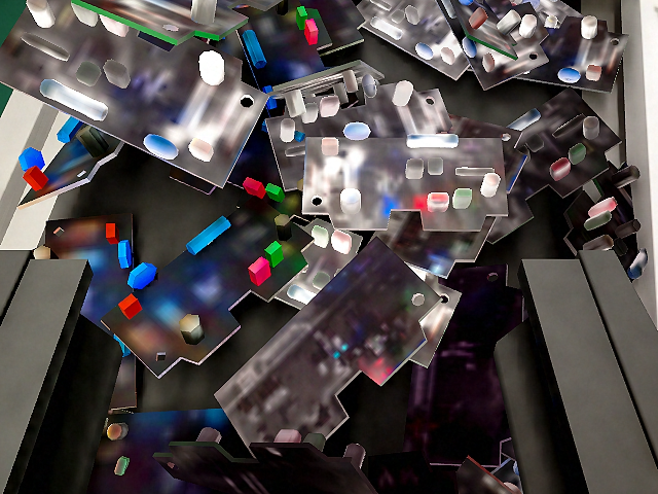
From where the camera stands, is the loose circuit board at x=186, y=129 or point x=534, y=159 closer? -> The loose circuit board at x=186, y=129, I think.
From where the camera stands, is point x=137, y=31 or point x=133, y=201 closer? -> Point x=137, y=31, I think.
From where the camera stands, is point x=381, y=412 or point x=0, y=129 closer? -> Point x=381, y=412, I think.
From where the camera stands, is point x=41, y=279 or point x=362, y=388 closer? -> Point x=41, y=279, I think.
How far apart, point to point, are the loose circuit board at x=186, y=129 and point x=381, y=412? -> I get 13.7 centimetres.
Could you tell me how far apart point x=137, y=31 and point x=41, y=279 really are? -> That's roughly 13.9 centimetres.
